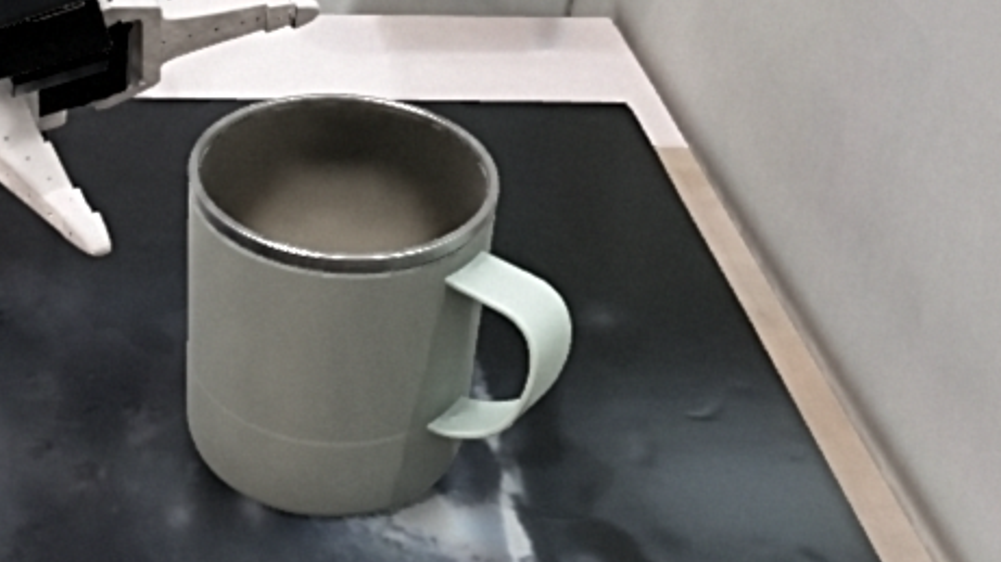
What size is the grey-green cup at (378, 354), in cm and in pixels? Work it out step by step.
Real size ≈ 12.4 cm
Edges: (378, 97), (378, 512)
Apparent size = 512 - 97 = 415 px
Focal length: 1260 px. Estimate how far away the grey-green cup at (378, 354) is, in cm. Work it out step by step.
Depth = focal length · real size / apparent size = 1260 · 12.4 / 415 = 37.6 cm
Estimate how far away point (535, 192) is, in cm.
52.3
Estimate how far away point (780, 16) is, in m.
0.470
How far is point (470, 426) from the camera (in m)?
0.353
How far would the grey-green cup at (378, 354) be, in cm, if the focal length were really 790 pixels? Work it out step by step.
Depth = focal length · real size / apparent size = 790 · 12.4 / 415 = 23.6 cm
